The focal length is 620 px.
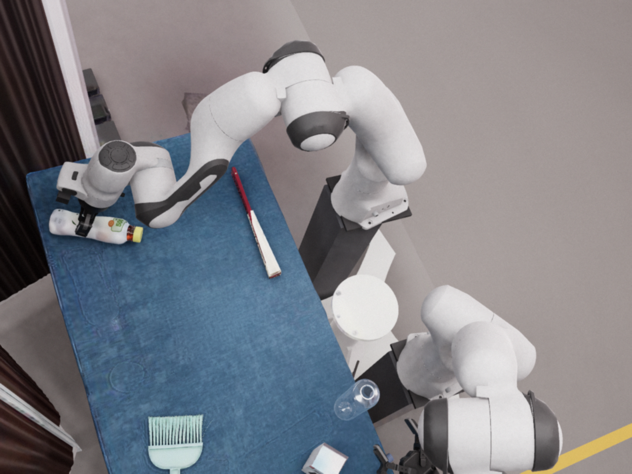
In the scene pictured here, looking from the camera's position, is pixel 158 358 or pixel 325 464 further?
pixel 158 358

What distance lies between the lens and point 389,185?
1.675 m

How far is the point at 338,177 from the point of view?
5.821ft

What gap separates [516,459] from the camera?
938 mm

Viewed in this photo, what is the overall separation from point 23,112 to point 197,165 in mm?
519

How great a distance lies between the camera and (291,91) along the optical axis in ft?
3.776

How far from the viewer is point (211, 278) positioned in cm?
159.0

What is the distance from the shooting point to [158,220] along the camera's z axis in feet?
4.264

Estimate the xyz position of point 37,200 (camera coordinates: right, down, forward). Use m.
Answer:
(-0.710, -0.094, 1.589)

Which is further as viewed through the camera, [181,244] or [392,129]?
[181,244]

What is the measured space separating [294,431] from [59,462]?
0.720m

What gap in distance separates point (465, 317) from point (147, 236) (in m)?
0.834

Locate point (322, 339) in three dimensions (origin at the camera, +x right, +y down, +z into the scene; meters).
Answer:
(0.016, 0.261, 1.576)

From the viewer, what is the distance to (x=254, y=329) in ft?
5.109

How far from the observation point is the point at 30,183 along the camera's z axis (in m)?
1.604

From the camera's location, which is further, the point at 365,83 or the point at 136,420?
the point at 136,420

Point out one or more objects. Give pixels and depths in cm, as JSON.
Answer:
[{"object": "clear plastic bottle", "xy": [361, 392], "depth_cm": 132.2}, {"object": "folding fan", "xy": [267, 254], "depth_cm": 161.1}, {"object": "white cardboard box", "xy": [324, 456], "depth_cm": 133.6}, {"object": "green hand brush", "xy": [167, 452], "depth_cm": 139.8}, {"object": "white bottle", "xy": [108, 226], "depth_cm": 153.1}]

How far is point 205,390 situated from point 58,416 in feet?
2.332
